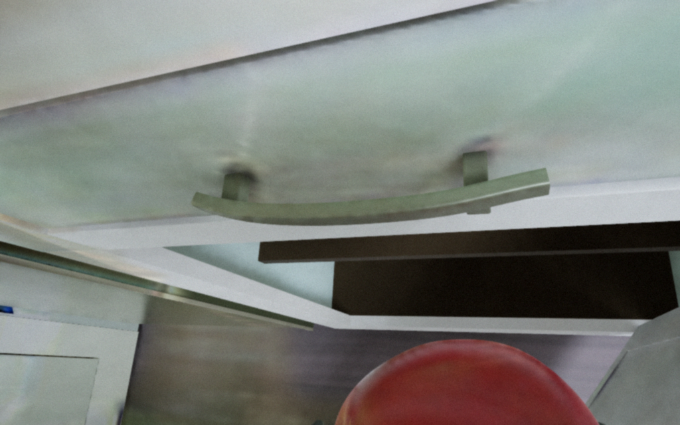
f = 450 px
From the lens, the spot at (13, 403) is about 82.7cm away.
The scene depth at the spot at (398, 30) is 11.2cm.
The distance between the lens and the spot at (484, 153) is 16.8cm.
